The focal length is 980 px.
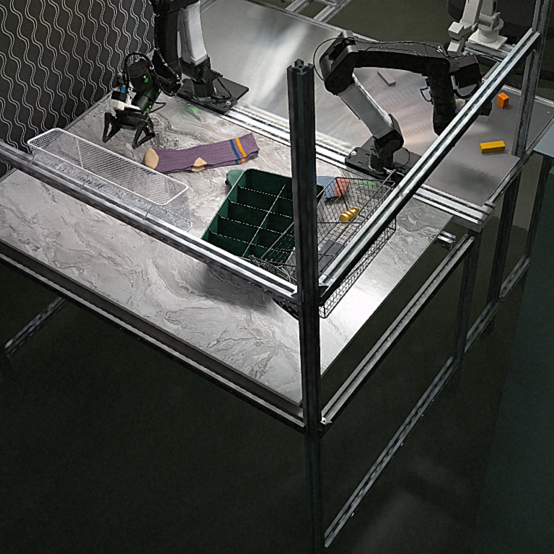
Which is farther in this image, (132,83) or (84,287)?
(132,83)

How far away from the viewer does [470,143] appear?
2.717 meters

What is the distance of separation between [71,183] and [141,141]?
57.6cm

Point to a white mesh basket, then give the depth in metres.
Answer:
(177, 215), 2.050 metres

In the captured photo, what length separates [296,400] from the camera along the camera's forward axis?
216.8cm

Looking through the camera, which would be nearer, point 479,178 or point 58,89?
point 479,178

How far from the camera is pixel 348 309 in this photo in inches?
92.07

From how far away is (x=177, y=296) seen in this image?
2.392m

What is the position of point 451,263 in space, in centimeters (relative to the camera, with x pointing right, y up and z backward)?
(44.3, 3.4, -248.3)

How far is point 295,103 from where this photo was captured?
1.494m

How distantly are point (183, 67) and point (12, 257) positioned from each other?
2.413ft

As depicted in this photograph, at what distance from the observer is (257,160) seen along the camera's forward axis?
2.719m

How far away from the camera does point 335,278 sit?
1870mm

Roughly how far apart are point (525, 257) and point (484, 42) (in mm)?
732

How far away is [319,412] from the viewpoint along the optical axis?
6.957ft

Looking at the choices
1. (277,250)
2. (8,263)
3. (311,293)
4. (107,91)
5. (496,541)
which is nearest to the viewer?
(311,293)

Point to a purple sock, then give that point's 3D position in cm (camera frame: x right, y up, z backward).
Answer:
(207, 154), at (-19.4, 34.1, -273.6)

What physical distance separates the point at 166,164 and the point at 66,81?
413 millimetres

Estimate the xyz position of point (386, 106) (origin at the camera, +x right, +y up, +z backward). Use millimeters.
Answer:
(317, 495, -2847)

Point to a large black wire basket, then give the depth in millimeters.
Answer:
(388, 172), 2043 millimeters
